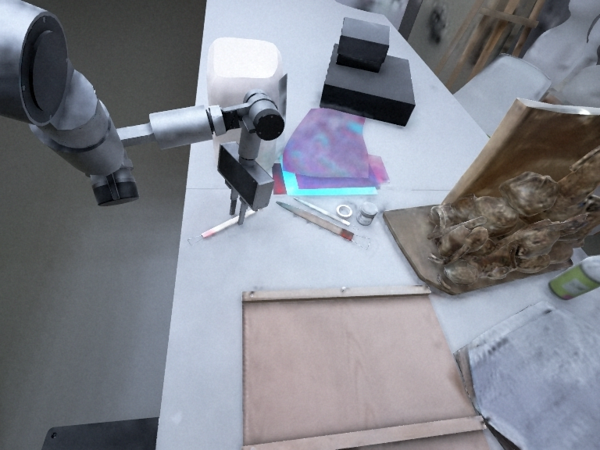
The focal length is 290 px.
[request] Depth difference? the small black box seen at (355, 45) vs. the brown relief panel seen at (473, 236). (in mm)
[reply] 493
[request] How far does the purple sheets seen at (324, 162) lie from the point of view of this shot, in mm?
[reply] 969
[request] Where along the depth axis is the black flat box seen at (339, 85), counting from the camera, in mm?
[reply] 1126
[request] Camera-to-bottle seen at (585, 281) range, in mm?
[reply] 700
